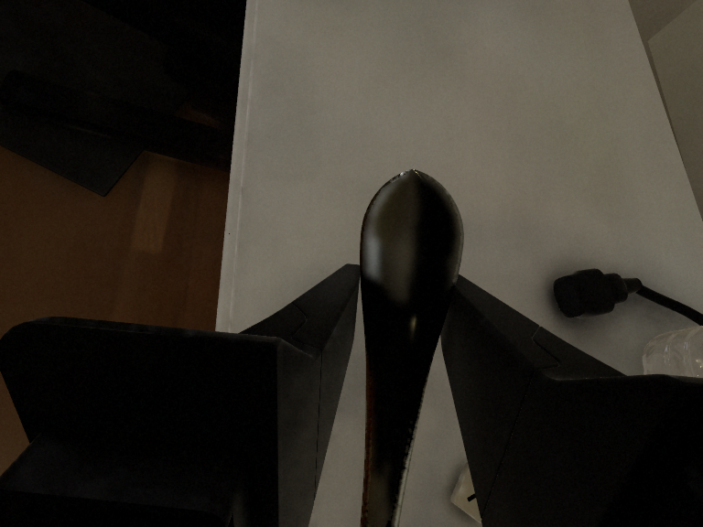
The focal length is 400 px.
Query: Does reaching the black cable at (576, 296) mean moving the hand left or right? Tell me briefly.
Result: The black cable at (576, 296)? right.
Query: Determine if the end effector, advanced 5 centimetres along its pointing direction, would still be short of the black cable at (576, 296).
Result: yes
